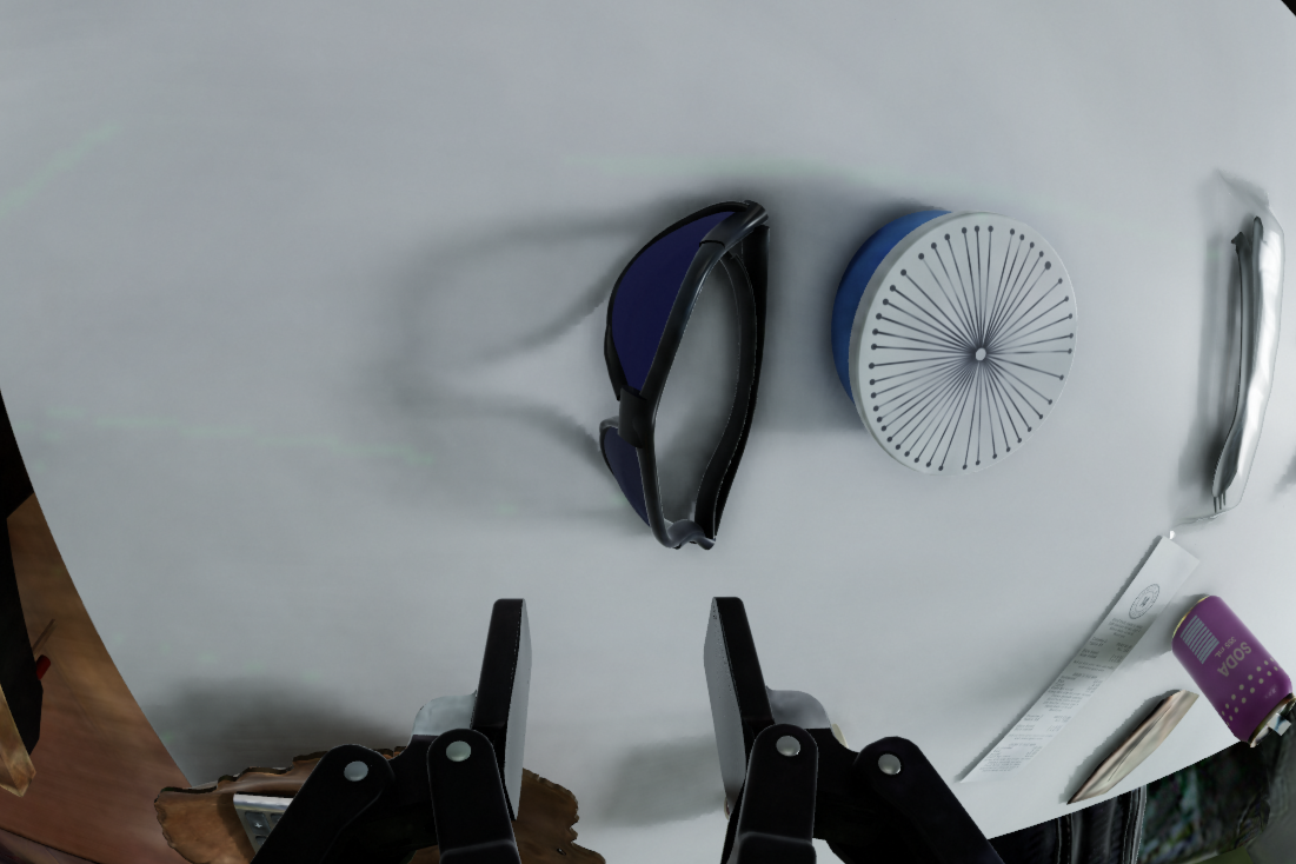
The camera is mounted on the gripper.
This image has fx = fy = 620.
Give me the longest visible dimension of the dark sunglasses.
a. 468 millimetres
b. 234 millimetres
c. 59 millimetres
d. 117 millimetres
d.
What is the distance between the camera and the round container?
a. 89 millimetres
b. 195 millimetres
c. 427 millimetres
b.
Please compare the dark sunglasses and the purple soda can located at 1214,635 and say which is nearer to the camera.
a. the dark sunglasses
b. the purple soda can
a.
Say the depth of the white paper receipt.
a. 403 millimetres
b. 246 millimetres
a.
